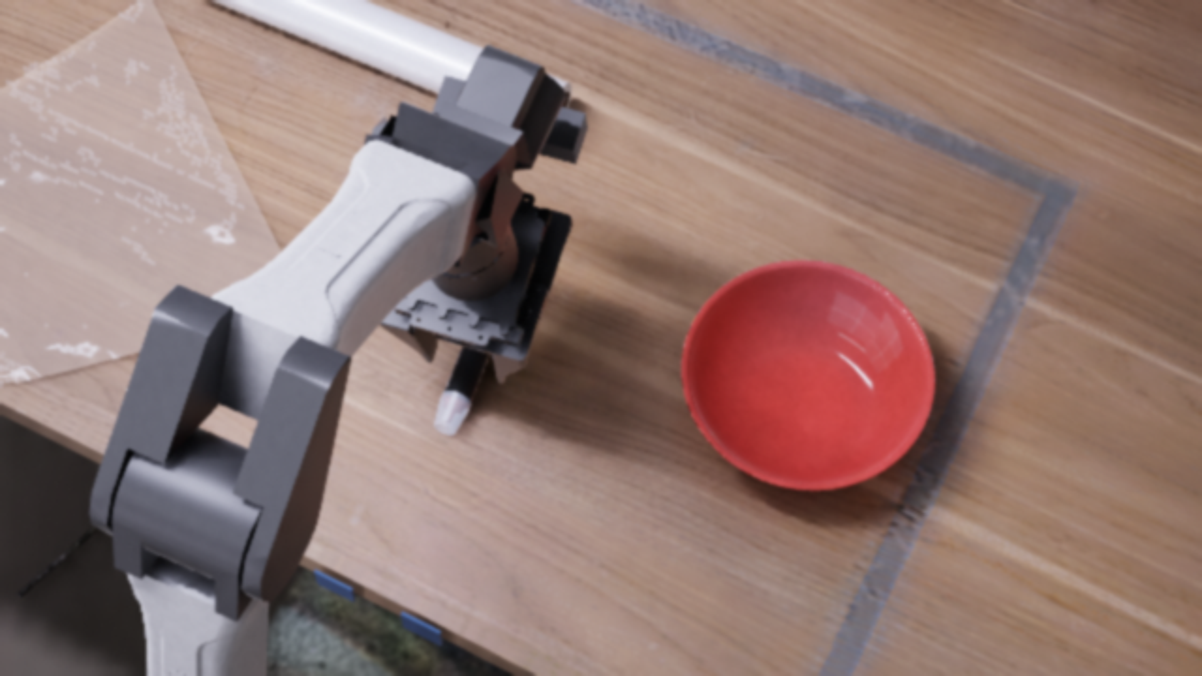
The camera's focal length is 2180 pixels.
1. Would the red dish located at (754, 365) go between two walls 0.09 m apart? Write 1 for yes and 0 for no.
0
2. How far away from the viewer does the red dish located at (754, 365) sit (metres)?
1.45 m
